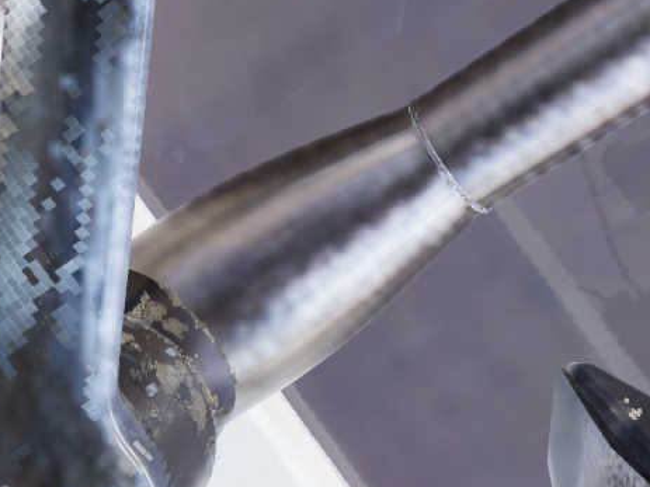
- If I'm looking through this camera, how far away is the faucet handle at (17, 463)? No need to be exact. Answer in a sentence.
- The faucet handle at (17, 463) has a depth from the camera of 8 in.
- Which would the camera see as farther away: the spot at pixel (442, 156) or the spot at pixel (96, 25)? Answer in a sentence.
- Of the spot at pixel (442, 156) and the spot at pixel (96, 25), the more remote from the camera is the spot at pixel (442, 156).
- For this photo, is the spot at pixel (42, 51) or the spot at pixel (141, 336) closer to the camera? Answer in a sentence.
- Depth-wise, of the spot at pixel (42, 51) and the spot at pixel (141, 336), the nearer is the spot at pixel (42, 51).
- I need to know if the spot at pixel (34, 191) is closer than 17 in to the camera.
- yes
